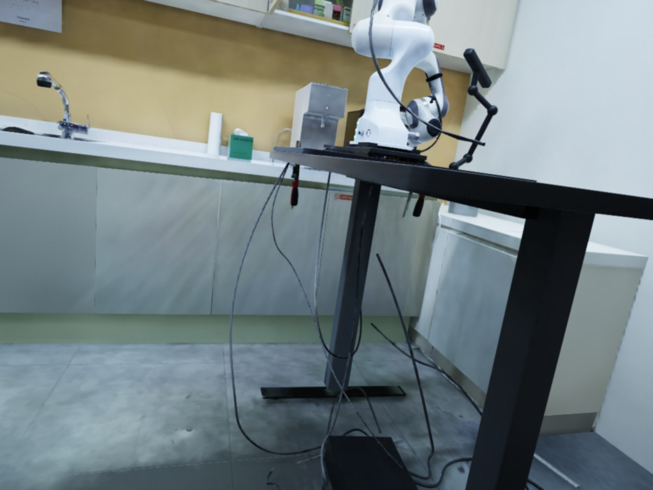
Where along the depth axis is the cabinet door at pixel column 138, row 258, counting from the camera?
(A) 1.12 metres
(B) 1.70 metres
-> (B)
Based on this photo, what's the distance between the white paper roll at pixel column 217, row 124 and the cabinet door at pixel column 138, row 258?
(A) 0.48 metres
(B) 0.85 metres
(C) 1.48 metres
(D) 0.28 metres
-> (B)
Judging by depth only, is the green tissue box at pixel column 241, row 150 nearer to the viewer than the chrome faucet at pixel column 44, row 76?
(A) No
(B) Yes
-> (A)
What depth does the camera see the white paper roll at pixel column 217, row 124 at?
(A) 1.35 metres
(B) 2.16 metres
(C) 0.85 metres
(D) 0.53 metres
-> (B)
